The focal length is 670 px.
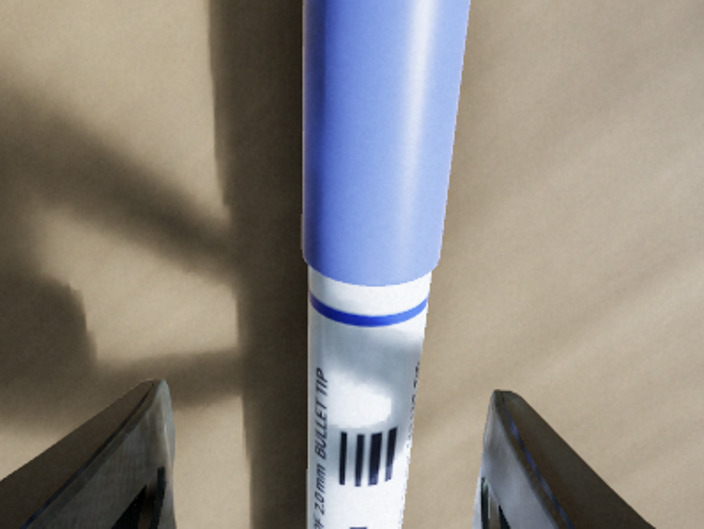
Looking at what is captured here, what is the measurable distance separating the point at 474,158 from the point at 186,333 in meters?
0.057

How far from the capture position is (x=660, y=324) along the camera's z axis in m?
0.112

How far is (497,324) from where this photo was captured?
0.113 m

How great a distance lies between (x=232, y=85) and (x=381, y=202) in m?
0.030

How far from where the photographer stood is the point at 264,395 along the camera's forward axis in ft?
0.404

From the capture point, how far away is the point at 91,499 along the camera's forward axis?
0.234 ft

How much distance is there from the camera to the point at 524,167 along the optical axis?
0.099 meters

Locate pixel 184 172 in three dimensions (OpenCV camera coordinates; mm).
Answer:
(-25, -14, 102)

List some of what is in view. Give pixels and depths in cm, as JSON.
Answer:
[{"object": "blue capped marker", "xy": [356, 75], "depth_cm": 7.5}]

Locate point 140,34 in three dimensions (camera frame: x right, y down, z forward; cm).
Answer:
(-2.9, -3.2, 9.2)

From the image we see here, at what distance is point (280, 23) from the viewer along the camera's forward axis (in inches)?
3.57

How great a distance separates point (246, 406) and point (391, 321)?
4.3 centimetres

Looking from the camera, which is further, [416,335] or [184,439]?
[184,439]

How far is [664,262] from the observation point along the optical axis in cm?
10.6

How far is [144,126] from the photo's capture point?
0.325ft

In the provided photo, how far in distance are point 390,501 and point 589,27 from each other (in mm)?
82

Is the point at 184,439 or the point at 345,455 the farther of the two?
the point at 184,439

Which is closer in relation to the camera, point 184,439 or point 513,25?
point 513,25
